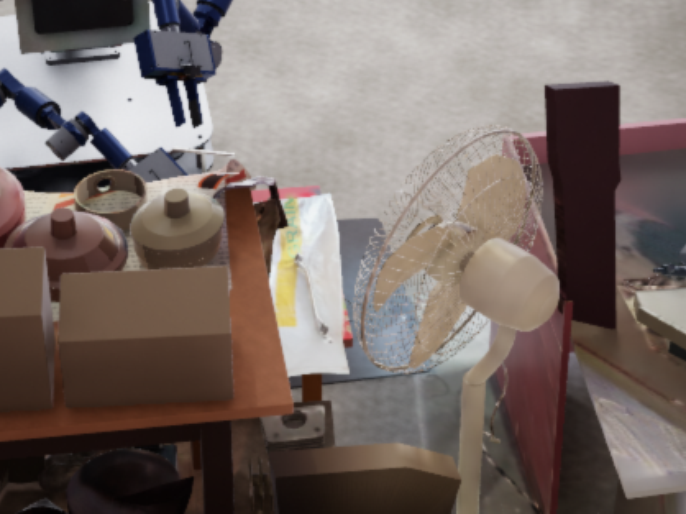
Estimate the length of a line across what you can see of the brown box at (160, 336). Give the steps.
Real size ≈ 27.0 cm
Endpoints: (57, 341), (231, 333)
Size in pixels = √((231 - 57)² + (341 - 333)²) = 174 px
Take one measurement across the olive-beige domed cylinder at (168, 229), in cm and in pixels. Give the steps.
Real size ≈ 15.9 cm
Endpoints: (129, 229), (223, 229)
Size in pixels = 223 - 129 = 94 px
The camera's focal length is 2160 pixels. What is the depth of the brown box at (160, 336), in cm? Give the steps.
Depth = focal length × real size / size in pixels = 2160 × 27.0 / 174 = 335.2 cm
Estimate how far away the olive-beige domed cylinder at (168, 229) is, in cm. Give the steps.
Depth = focal length × real size / size in pixels = 2160 × 15.9 / 94 = 365.4 cm
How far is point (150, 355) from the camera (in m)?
3.40
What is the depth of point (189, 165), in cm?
479.3
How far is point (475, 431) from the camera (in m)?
3.97
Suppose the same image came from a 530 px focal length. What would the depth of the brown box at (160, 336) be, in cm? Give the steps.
Depth = focal length × real size / size in pixels = 530 × 27.0 / 174 = 82.2 cm
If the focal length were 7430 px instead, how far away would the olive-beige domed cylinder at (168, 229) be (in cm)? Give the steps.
Depth = focal length × real size / size in pixels = 7430 × 15.9 / 94 = 1256.8 cm
